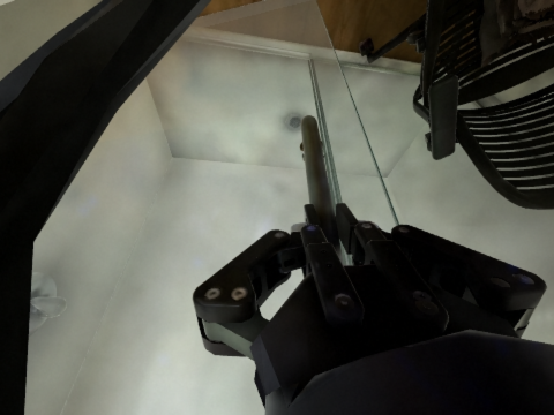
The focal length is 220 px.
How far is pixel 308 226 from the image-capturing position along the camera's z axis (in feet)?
0.418

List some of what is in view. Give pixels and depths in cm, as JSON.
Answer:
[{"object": "black chair", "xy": [454, 12], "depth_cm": 53.0}]

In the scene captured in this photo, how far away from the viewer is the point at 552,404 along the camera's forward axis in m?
0.027

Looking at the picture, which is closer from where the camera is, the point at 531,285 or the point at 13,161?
the point at 13,161

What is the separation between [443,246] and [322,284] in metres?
0.067

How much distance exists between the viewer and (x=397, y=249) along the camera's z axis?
0.093m

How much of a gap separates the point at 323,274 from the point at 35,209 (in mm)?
79

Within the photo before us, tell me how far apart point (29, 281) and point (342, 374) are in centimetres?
4.5

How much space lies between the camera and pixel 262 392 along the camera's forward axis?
6.8cm

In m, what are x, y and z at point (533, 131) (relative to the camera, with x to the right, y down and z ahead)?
(0.650, -0.187, 0.531)

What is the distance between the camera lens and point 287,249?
0.119m

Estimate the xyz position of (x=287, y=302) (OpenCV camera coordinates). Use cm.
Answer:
(0.5, 3.4, 8.0)

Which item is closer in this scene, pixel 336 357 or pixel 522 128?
pixel 336 357

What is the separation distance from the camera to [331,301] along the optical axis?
0.233 feet

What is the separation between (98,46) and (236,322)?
0.082m

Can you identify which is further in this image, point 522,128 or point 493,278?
point 522,128

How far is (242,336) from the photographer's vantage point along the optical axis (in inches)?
2.99

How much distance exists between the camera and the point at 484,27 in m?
0.534
